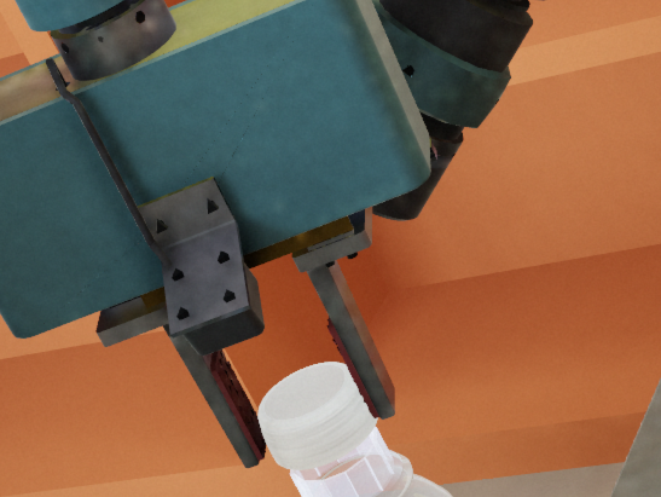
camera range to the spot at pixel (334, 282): 726 mm
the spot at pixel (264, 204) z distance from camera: 699 mm
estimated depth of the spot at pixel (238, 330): 688 mm
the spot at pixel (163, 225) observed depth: 698 mm
